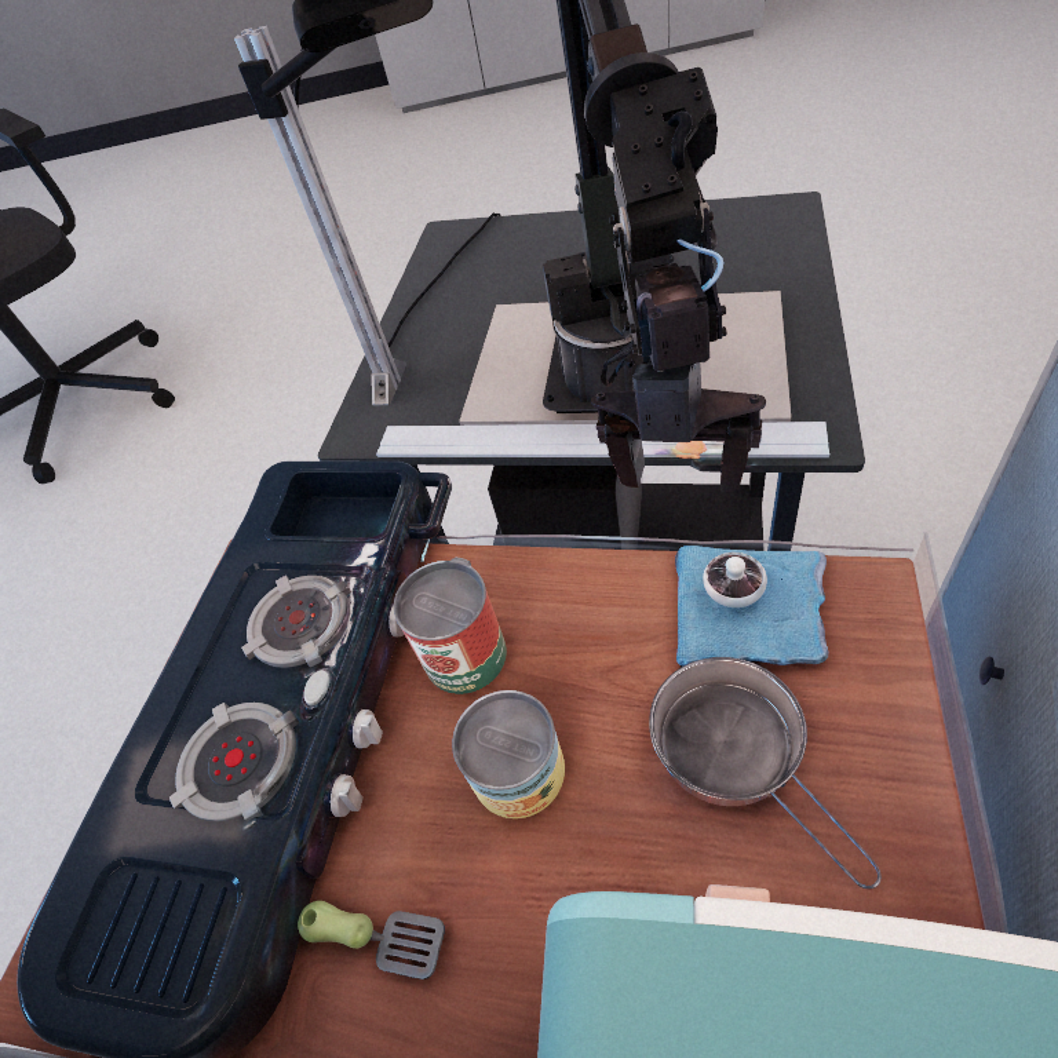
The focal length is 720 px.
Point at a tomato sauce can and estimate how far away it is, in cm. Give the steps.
Location: (427, 612)
Endpoints: (422, 566), (483, 687)
Size in pixels = sqrt((483 - 422)^2 + (687 - 566)^2) = 136 px
Physical size ≈ 10.2 cm
Distance = focal length * physical size / size in pixels = 720 * 10.2 / 136 = 54.0 cm
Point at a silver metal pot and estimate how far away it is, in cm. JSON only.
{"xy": [717, 714], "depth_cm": 50.1}
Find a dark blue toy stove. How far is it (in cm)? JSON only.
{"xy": [192, 785], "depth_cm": 48.0}
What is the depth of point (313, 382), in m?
2.056
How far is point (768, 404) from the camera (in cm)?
68.0
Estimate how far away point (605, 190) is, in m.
0.569
